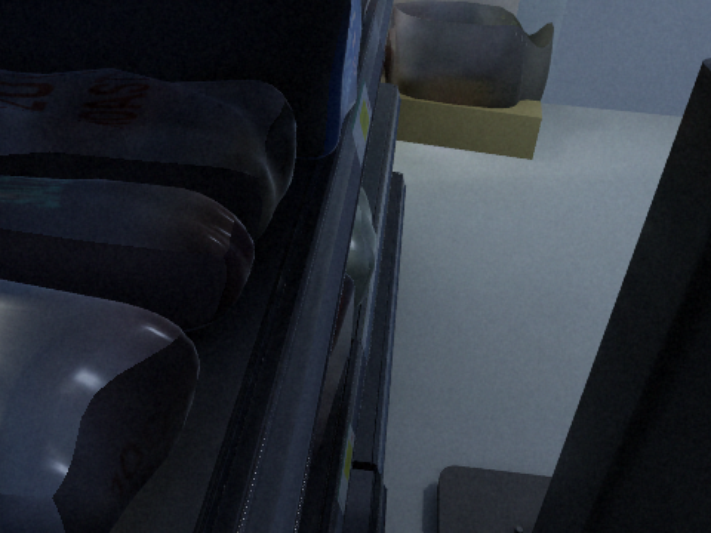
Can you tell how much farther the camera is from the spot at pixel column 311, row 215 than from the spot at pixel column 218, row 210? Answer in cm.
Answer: about 9.1 cm
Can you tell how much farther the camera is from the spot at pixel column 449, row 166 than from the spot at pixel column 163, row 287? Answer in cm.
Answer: about 193.0 cm
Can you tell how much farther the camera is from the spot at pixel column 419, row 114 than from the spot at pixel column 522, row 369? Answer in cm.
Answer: about 79.0 cm
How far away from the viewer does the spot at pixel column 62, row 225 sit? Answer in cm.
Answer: about 21.1 cm
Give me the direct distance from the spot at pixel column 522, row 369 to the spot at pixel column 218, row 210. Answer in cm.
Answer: about 127.8 cm
